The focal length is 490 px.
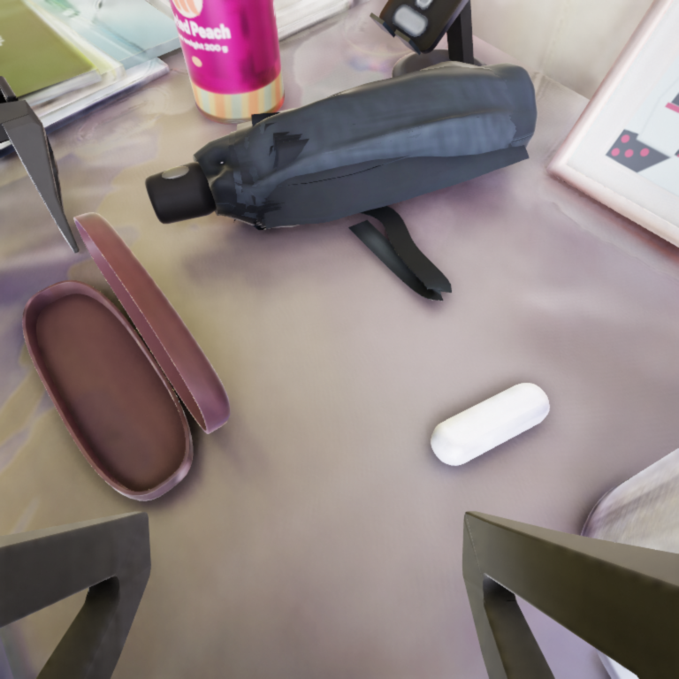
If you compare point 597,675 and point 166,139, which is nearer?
point 597,675

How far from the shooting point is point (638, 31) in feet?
1.07

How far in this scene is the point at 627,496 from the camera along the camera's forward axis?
212mm

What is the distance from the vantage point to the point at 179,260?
341 millimetres

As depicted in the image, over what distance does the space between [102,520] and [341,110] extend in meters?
0.29

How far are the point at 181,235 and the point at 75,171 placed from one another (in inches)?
4.71

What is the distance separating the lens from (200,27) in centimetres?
36.1

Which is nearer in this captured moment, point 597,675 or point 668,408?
point 597,675

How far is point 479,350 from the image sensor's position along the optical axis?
0.983ft

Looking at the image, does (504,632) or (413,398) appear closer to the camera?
(504,632)

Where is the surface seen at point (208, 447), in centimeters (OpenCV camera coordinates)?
(-7.1, 5.9, 26.7)

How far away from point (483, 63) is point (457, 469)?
392 mm

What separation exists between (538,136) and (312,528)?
36.2cm

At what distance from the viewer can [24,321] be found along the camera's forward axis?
0.29 metres

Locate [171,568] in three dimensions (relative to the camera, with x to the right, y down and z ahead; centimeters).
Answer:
(-8.0, 10.9, 23.4)

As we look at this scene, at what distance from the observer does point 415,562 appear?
0.23 m

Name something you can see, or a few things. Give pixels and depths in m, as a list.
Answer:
- book [298,28]: 0.506 m
- white small case [507,409]: 0.259 m
- brown glasses case [87,324]: 0.306 m
- black compact umbrella [280,167]: 0.308 m

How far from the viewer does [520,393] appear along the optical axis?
26.4 centimetres
